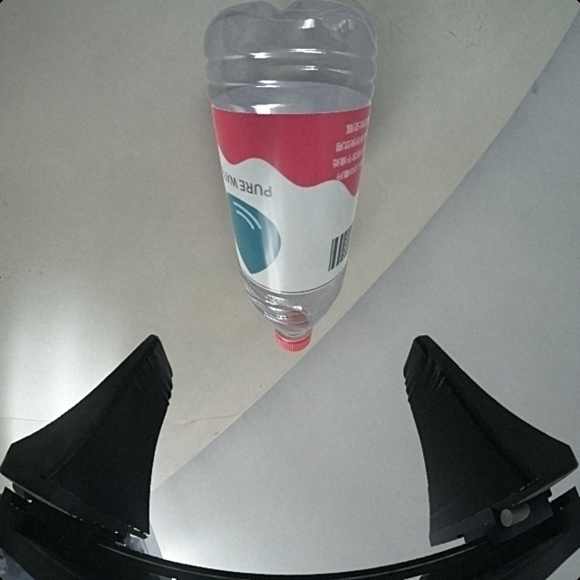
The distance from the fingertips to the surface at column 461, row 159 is 227 mm.
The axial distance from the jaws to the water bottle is 17 mm.
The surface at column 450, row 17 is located 221 mm from the end effector's fingertips.
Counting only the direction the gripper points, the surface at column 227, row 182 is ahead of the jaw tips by 38 mm.
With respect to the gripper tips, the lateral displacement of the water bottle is 4 mm to the right.
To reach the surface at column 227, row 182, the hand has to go left.
